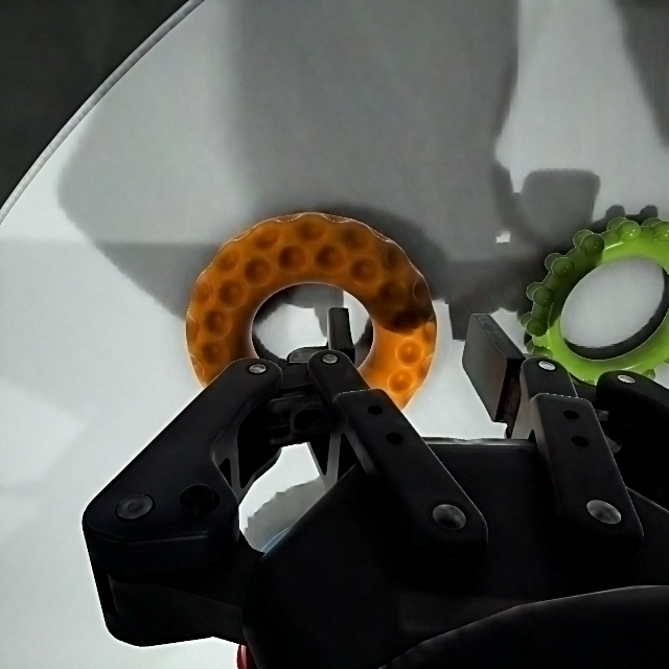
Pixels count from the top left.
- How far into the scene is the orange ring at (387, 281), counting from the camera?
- 14.9 cm
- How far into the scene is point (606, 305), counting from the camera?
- 18.0 cm
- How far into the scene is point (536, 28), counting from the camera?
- 14.0 cm
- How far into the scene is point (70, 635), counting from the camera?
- 25.6 cm
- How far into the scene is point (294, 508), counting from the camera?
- 22.1 cm
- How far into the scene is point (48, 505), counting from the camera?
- 21.5 cm
